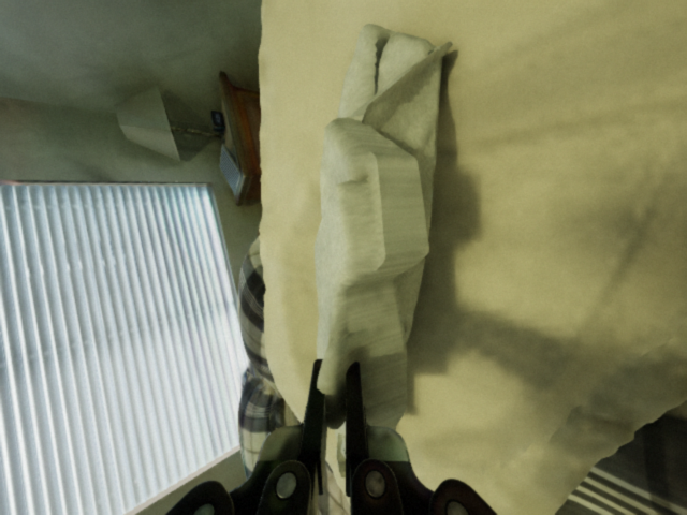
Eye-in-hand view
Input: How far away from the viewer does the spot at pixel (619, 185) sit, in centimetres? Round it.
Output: About 11cm.
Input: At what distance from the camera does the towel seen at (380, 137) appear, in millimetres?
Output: Maybe 103mm.
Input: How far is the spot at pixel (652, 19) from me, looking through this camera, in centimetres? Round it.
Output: 9cm.
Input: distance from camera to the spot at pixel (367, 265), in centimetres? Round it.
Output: The spot at pixel (367, 265) sits about 9cm away.
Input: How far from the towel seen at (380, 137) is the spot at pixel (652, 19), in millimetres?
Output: The distance is about 114mm.
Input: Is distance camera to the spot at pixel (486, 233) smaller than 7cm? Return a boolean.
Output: false
